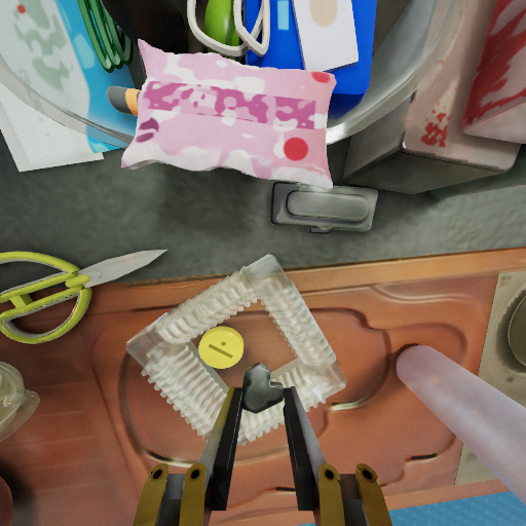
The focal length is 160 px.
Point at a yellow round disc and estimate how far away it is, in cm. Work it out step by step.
Position in the image: (215, 352)
Edge pixels: (198, 347), (243, 347)
Size in pixels = 243 − 198 = 45 px
Actual size ≈ 4.6 cm
Depth = focal length × actual size ÷ size in pixels = 160 × 4.6 ÷ 45 = 16.4 cm
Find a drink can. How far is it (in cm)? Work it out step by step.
Position in the image: (468, 402)
Edge pixels: (456, 436), (500, 392)
Size in pixels = √((500 − 456)² + (436 − 392)²) = 62 px
Actual size ≈ 5.5 cm
Depth = focal length × actual size ÷ size in pixels = 160 × 5.5 ÷ 62 = 14.2 cm
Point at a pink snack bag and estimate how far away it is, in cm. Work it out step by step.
Position in the image: (264, 128)
Edge pixels: (137, 104), (326, 130)
Size in pixels = √((326 − 137)² + (130 − 104)²) = 191 px
Actual size ≈ 8.2 cm
Depth = focal length × actual size ÷ size in pixels = 160 × 8.2 ÷ 191 = 6.9 cm
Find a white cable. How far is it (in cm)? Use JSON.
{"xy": [211, 42], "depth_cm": 7.4}
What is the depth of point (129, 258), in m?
0.162
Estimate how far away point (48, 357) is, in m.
0.183
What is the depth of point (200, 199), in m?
0.160
